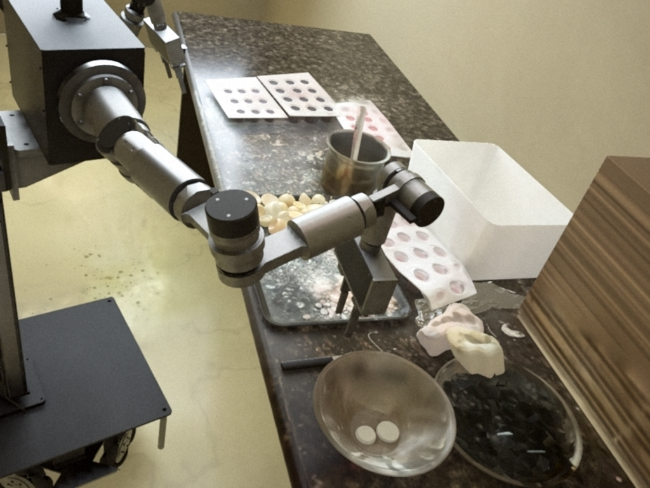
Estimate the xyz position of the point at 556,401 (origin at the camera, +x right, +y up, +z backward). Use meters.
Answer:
(0.449, -0.306, -1.178)

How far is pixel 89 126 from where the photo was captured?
1.096 m

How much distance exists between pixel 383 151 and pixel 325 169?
163 mm

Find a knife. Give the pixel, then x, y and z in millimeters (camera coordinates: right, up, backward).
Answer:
(327, 359), at (5, -216, -1138)

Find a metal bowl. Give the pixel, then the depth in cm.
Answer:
[392, 391], 109.0 cm

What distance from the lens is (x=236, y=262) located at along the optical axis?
73.4cm

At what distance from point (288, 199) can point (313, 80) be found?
0.719m

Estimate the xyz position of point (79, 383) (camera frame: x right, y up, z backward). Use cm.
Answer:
(-69.6, -39.4, -171.5)

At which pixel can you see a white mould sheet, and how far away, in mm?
[250, 95], 1881 mm

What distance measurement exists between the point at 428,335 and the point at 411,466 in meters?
0.292

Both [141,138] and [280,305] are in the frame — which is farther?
[280,305]

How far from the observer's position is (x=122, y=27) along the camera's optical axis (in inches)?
45.69

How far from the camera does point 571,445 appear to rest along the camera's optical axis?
1109mm

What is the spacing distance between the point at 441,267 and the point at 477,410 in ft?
1.260

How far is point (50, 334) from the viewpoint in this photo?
182.5 cm

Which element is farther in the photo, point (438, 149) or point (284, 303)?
point (438, 149)

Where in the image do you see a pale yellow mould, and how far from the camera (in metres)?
(485, 349), 1.163 metres

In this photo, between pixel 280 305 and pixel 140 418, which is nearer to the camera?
pixel 280 305

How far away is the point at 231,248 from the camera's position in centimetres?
72.6

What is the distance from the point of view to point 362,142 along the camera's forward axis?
1.644 meters

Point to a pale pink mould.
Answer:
(429, 338)

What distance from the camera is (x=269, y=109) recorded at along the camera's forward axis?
184.3cm
